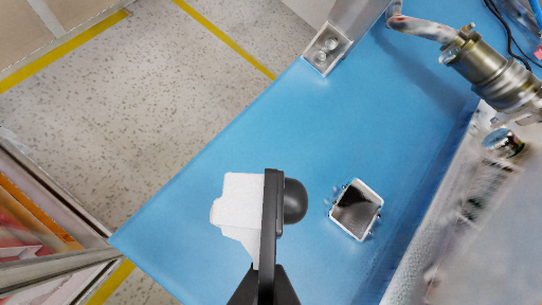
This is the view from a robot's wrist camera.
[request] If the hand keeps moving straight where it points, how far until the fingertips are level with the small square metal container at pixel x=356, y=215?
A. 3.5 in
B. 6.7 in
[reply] B
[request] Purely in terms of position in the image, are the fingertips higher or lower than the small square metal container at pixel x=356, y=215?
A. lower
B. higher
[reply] A
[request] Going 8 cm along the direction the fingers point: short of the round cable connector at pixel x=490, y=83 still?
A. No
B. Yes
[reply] B
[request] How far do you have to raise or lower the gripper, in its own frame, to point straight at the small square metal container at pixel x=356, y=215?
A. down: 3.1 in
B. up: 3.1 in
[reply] A
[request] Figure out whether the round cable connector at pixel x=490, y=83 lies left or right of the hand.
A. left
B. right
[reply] B
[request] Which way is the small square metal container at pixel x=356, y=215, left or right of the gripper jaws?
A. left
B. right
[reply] B
